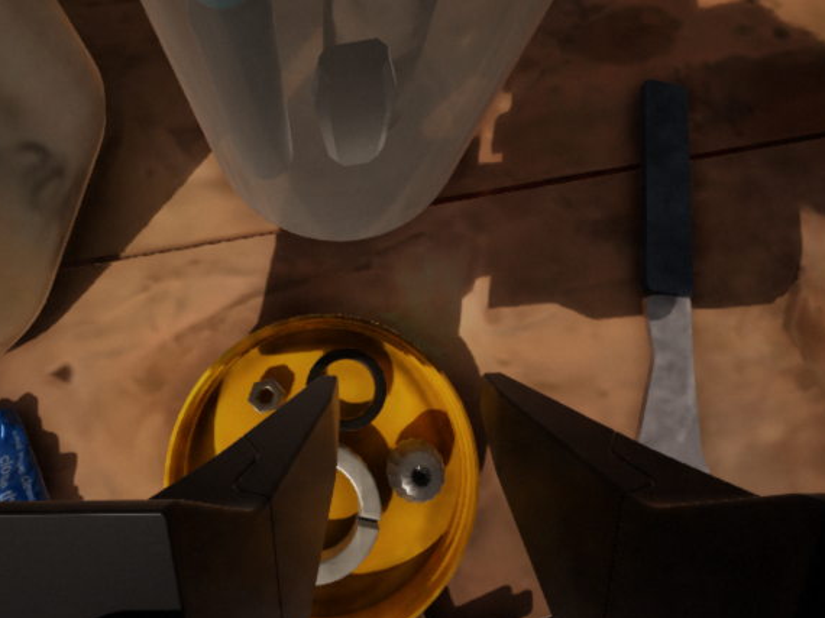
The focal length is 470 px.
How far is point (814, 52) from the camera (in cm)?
20.5
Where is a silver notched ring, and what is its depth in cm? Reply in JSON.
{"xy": [368, 492], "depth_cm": 13.9}
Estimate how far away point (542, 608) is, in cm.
14.7
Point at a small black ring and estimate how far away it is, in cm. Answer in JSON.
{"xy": [379, 392], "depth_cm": 15.1}
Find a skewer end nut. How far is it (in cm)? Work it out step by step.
Pixel: (410, 469)
Opposite edges: (386, 471), (445, 471)
Size in the image = 445 - 386 = 59 px
Actual size ≈ 1.8 cm
Distance from the camera = focal length · actual size / size in the image = 470 · 1.8 / 59 = 14.3 cm
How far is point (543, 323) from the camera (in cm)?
16.9
